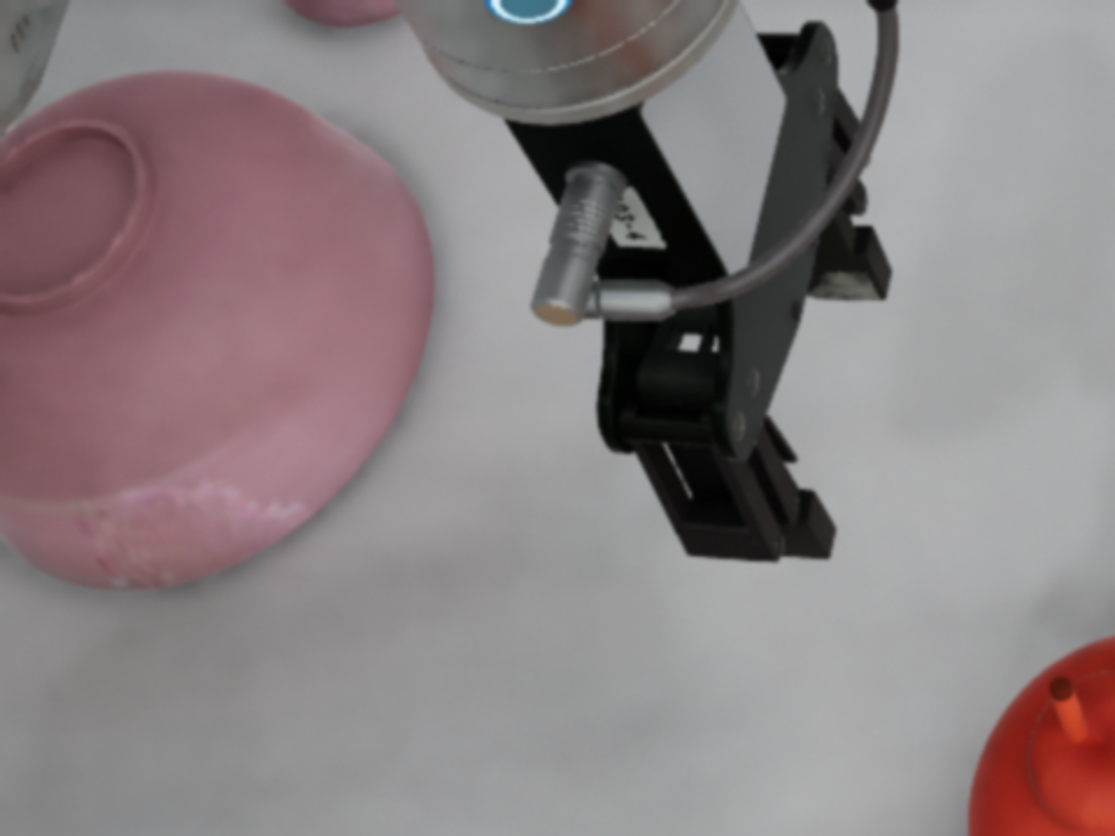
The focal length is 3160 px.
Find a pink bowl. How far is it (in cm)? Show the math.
Location: (252, 234)
Opposite edges: (217, 74), (217, 572)
Apparent size = 572 − 74 = 498 px
Actual size ≈ 13.3 cm
Distance = focal length × actual size / apparent size = 3160 × 13.3 / 498 = 84.4 cm
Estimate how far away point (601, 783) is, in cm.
76.7
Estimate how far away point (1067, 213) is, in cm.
79.0
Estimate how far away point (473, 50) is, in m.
0.490
